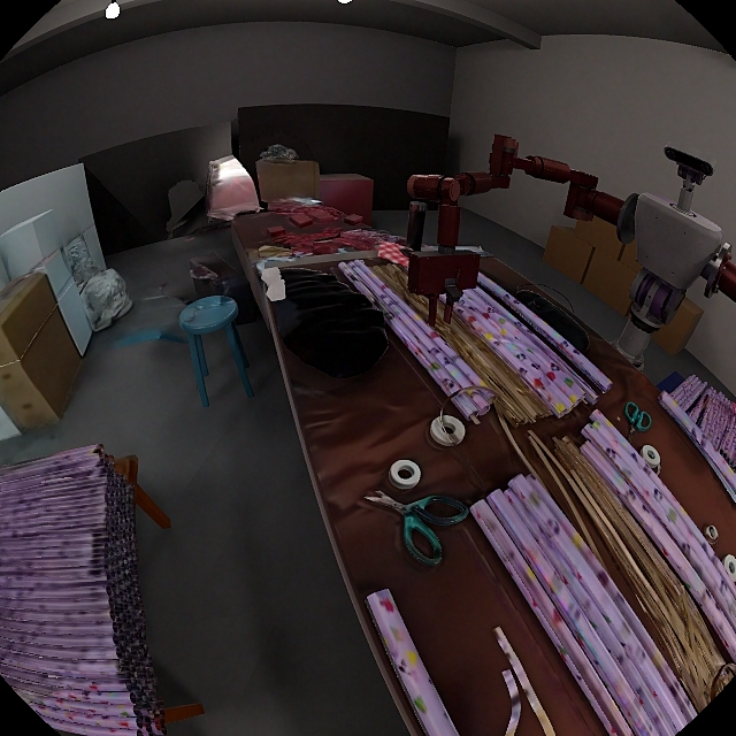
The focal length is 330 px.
The depth at pixel (315, 293) is 83 cm.
The nearer to the camera, of pixel (253, 511) and the black bag at pixel (332, 322), is the black bag at pixel (332, 322).
In this image, the depth of the purple roll at pixel (437, 342) is roughly 74 cm.
